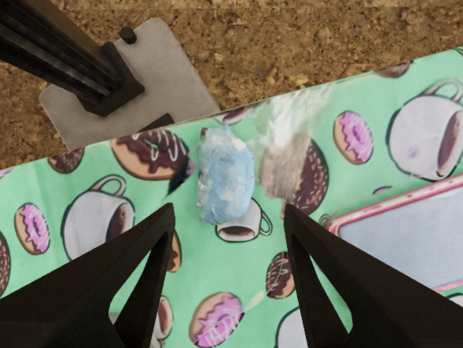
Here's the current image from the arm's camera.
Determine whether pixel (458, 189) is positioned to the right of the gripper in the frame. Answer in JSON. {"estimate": true}
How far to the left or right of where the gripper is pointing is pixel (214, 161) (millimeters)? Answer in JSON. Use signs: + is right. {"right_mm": -11}
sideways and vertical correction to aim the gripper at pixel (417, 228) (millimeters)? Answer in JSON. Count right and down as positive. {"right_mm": 154, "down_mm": 53}
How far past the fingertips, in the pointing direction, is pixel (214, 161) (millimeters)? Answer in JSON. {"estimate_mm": 58}
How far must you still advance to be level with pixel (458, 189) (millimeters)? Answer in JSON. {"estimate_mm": 62}
